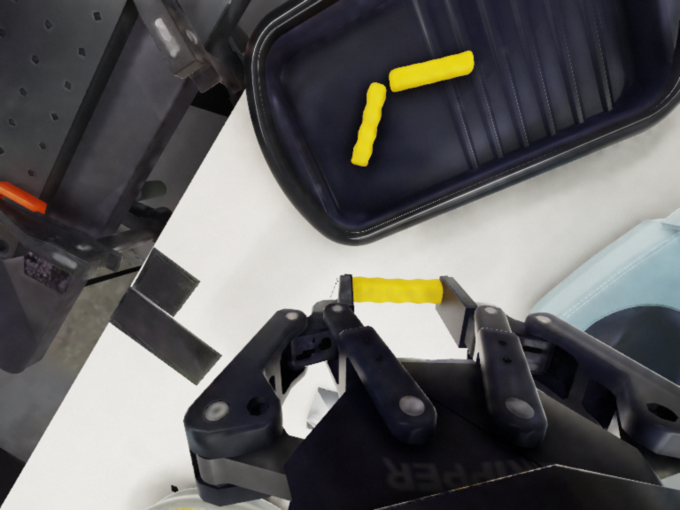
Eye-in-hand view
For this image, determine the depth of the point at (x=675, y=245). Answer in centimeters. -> 17.7 cm
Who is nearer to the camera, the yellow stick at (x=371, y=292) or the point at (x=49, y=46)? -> The yellow stick at (x=371, y=292)
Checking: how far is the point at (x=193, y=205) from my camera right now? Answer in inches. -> 9.8 in
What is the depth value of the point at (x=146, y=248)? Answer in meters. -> 1.100 m
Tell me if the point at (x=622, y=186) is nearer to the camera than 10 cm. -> No
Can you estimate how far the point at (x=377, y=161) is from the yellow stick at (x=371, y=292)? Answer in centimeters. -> 10.7 cm
